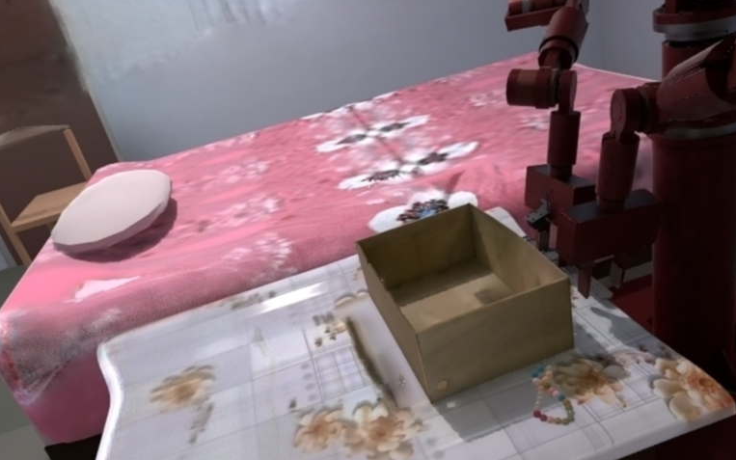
Seen from the camera, the multicolour bead bracelet at [541, 382] lies at a depth of 2.5 feet.
Going straight from the multicolour bead bracelet at [541, 382] to the brown cardboard box at [446, 291] covers 0.9 feet.
The camera depth at point [531, 64] is 7.6 feet.
The z-distance from the camera to the brown cardboard box at [446, 291] is 3.3 feet.
